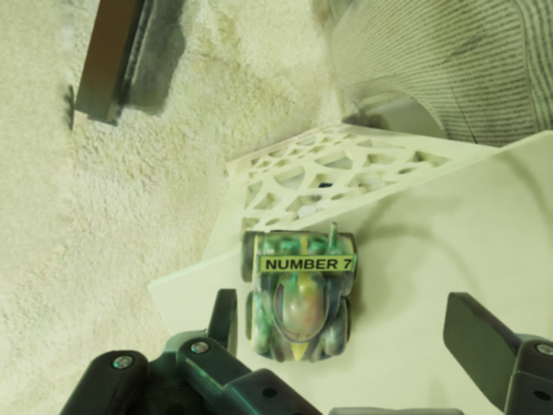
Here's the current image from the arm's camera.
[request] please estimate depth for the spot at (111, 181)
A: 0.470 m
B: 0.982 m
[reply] B
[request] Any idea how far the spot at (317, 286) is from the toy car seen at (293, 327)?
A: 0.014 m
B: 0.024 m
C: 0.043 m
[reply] B
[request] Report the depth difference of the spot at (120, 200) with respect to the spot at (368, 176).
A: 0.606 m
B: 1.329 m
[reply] A
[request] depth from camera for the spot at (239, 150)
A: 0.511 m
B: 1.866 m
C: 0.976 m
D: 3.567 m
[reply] C
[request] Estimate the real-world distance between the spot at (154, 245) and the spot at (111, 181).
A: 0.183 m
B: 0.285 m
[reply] A
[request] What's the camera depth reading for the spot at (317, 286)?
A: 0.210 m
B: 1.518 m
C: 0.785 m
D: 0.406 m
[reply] A
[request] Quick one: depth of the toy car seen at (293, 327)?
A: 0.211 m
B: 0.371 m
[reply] A
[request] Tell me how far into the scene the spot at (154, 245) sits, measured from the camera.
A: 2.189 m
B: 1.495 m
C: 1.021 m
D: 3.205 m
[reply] C
